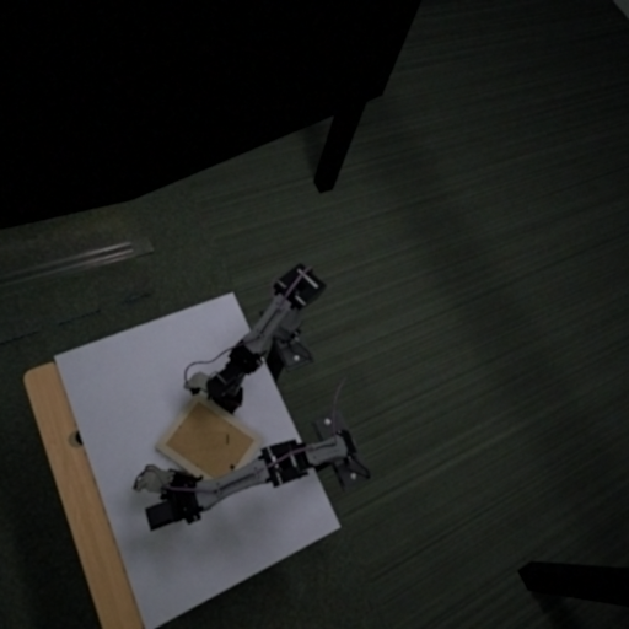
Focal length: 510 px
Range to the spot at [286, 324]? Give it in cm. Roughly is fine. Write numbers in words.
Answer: One hundred forty-seven centimetres
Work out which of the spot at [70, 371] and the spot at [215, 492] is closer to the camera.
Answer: The spot at [215, 492]
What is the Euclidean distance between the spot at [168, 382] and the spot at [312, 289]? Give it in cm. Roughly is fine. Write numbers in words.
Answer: Fifty-seven centimetres
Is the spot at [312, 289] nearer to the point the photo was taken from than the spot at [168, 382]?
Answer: Yep
